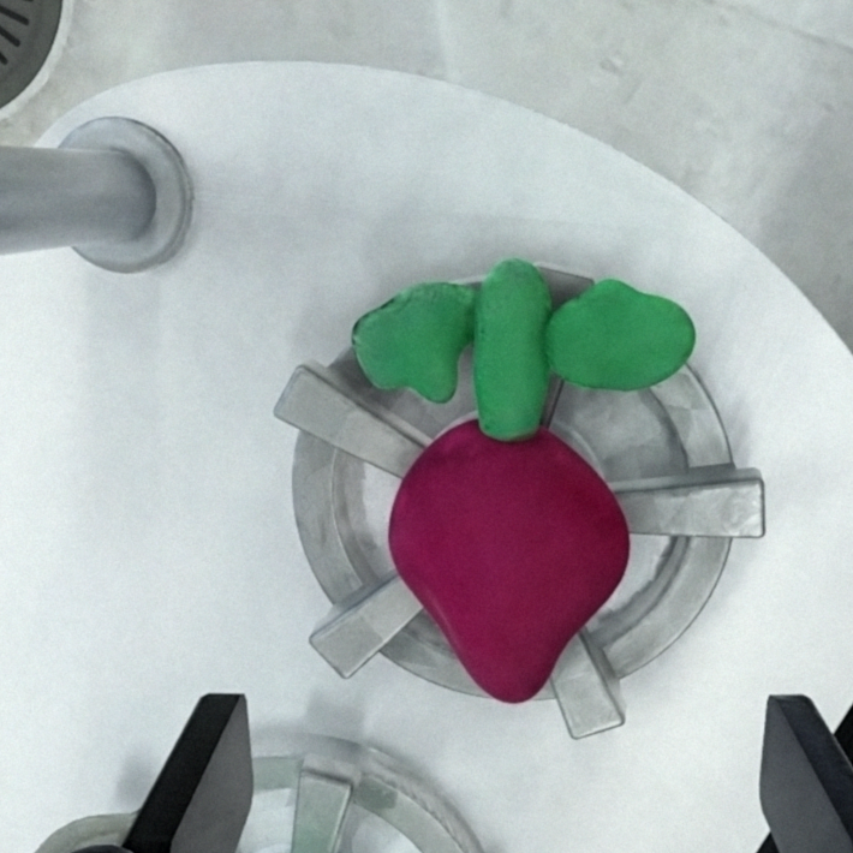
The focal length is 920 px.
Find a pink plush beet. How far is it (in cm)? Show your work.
Position in the image: (458, 535)
Opposite edges: (437, 629), (541, 275)
Size in pixels = √((541 - 437)² + (629 - 275)²) = 369 px
Actual size ≈ 9.4 cm
Distance = focal length · actual size / size in pixels = 920 · 9.4 / 369 = 23.4 cm
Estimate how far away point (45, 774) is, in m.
0.323
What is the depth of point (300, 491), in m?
0.274
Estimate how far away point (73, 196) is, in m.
0.222
